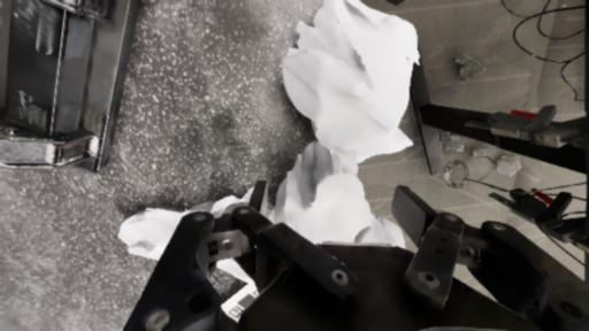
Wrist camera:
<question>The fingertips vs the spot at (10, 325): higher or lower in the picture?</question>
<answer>higher</answer>
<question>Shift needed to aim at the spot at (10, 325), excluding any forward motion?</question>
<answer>35.9 centimetres to the left and 20.2 centimetres down</answer>
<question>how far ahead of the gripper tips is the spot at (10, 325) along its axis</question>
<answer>5.1 centimetres</answer>
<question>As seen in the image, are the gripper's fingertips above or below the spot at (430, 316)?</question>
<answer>above</answer>
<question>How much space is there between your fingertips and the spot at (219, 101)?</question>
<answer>12.2 centimetres</answer>
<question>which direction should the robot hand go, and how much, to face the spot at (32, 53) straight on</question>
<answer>18.8 centimetres to the left and 8.9 centimetres up</answer>
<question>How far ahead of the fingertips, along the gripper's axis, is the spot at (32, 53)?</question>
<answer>1.4 centimetres</answer>
